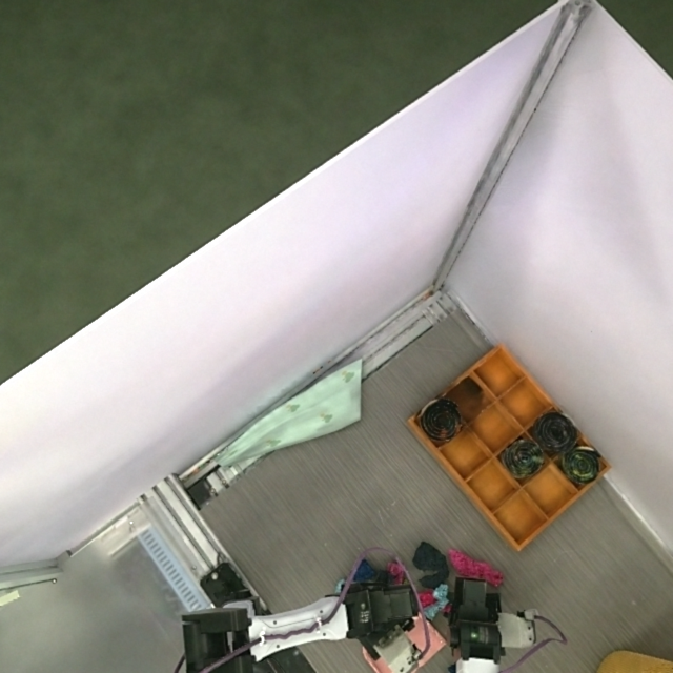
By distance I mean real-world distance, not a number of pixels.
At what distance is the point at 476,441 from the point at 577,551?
1.011ft

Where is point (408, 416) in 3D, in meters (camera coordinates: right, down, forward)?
(0.157, 0.176, 1.602)

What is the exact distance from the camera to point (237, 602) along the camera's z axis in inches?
53.25

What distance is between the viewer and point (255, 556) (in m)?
1.529

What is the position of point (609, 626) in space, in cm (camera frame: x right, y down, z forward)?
(55.9, 59.3, 150.4)

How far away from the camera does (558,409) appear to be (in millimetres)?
1561

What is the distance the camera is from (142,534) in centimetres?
153.4

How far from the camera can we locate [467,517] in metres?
1.552

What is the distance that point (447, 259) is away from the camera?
154.0cm

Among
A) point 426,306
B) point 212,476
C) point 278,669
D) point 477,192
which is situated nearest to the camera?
point 477,192

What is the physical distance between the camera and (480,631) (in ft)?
4.014

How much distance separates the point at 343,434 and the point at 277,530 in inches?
9.62

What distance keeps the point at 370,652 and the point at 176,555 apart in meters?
0.450

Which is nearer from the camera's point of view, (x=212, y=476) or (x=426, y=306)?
(x=212, y=476)

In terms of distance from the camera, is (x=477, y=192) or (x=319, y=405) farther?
(x=319, y=405)

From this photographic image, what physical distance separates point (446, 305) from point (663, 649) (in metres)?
0.840

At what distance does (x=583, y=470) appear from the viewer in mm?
1524
